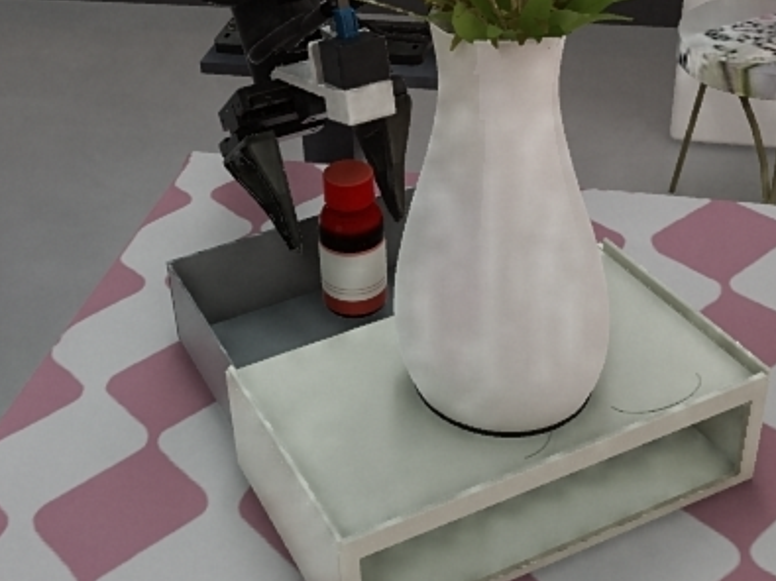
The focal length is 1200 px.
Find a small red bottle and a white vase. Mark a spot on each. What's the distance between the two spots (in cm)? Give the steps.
Small red bottle: at (346, 240), depth ≈ 74.2 cm
White vase: at (511, 244), depth ≈ 53.8 cm
Difference in the image plane ≈ 6.1 cm
Depth difference = 74.2 - 53.8 = 20.4 cm
Total distance = √(difference in the image plane² + depth difference²) = √(6.1² + 20.4²) = 21.3 cm
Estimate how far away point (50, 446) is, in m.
0.712
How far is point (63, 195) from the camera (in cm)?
245.7
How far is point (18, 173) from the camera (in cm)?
254.9
